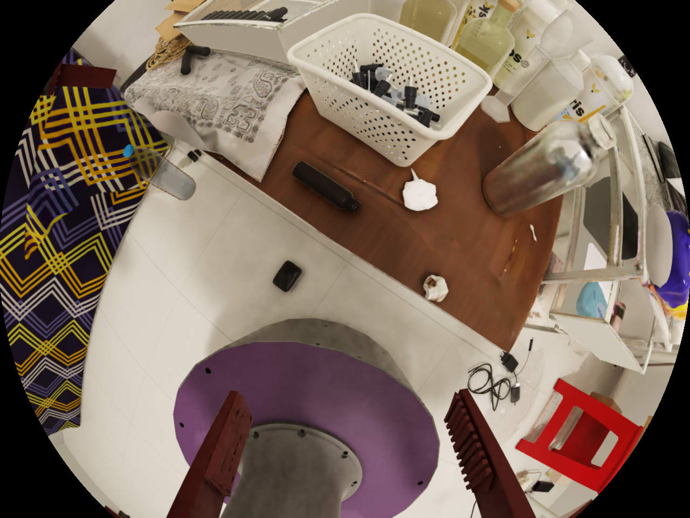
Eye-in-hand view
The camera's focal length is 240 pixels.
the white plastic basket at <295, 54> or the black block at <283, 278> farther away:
black block
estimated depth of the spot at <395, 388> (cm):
35
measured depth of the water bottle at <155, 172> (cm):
48
